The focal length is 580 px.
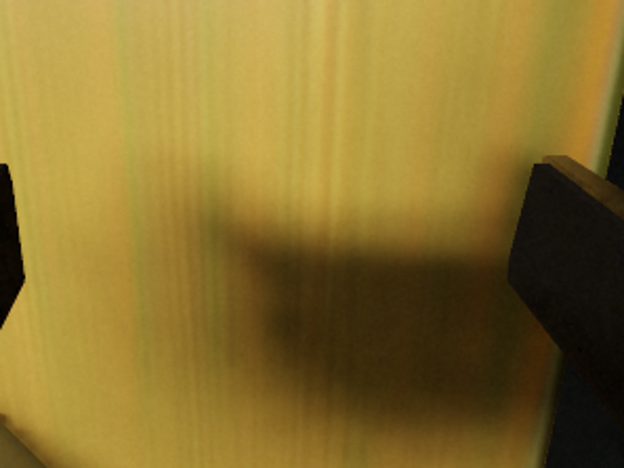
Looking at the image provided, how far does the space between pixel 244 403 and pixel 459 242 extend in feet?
0.301

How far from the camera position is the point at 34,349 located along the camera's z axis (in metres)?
0.194

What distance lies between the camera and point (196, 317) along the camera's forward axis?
195 mm

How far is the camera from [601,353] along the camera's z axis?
0.297ft

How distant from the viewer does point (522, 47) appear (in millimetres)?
166

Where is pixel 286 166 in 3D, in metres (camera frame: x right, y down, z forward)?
(-0.009, -0.021, 0.174)

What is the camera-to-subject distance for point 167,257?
18.3cm

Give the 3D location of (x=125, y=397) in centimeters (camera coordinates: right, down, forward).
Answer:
(-6.7, 5.7, 20.7)

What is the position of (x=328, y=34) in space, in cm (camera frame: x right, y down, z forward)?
(0.4, -5.6, 15.8)

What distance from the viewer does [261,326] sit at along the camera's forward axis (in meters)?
0.198

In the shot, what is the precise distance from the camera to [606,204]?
0.091m

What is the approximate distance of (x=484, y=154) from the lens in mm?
179

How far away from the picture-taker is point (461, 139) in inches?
6.92
